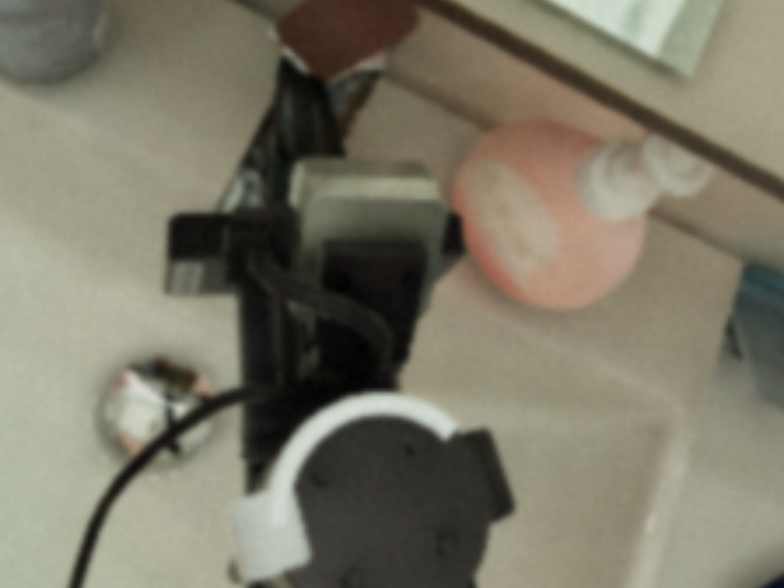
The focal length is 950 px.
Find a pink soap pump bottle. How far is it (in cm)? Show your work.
Position in the image: (495, 204)
Endpoints: (500, 126), (592, 300)
Span in pixels = √((592 − 500)² + (300 − 126)²) = 197 px
Actual span ≈ 10.2 cm
Distance = focal length × actual span ÷ span in pixels = 950 × 10.2 ÷ 197 = 49.2 cm
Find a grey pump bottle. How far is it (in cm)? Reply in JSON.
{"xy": [57, 15], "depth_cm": 42.1}
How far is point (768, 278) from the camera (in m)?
0.633
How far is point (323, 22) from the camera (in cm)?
37.9
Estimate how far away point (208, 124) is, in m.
0.532
